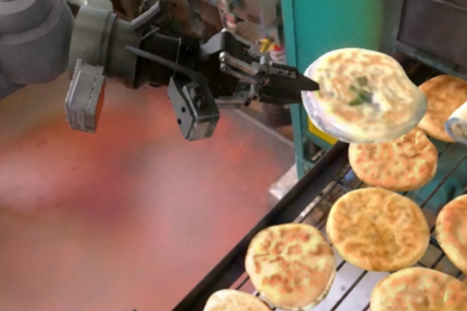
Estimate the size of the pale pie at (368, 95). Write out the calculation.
Actual span ~ 12.3 cm
Opposite edges: (302, 95), (424, 95)
Apparent span = 424 - 302 = 122 px
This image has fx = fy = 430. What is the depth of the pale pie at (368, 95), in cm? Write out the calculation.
Distance from the camera = focal length * actual span / apparent span = 430 * 12.3 / 122 = 43.4 cm
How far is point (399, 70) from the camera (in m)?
0.457
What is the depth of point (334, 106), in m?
0.440
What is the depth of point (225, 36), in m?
0.409
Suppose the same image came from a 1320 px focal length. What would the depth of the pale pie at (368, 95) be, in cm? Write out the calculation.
Distance from the camera = focal length * actual span / apparent span = 1320 * 12.3 / 122 = 133.1 cm
